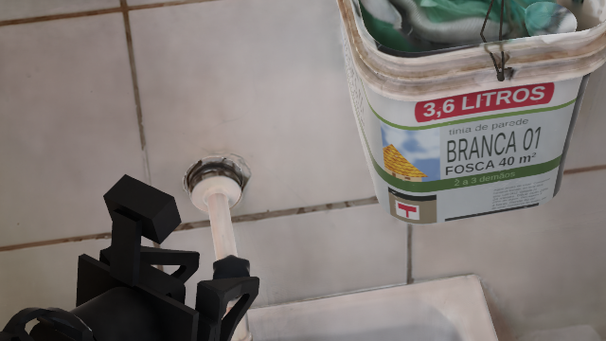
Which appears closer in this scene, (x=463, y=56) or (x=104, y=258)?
(x=463, y=56)

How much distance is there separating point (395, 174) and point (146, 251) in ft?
0.593

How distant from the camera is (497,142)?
95.1 cm

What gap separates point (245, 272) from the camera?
1021 millimetres

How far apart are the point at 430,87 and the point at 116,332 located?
25.3 centimetres

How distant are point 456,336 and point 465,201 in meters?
0.299

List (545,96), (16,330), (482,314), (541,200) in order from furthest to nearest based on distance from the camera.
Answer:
(482,314), (541,200), (545,96), (16,330)

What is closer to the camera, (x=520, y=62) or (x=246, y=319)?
(x=520, y=62)

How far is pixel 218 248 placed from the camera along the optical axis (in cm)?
109.5

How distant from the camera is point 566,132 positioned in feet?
3.168

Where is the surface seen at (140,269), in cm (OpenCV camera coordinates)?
(-11.0, 6.7, 95.8)

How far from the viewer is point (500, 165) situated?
970 millimetres

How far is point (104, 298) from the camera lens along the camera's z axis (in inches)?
36.40

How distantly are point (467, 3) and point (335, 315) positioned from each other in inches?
17.34

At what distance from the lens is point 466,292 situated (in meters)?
1.269

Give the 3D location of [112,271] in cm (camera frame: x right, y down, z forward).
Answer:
(-12.4, 6.6, 92.1)

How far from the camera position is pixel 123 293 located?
93.2cm
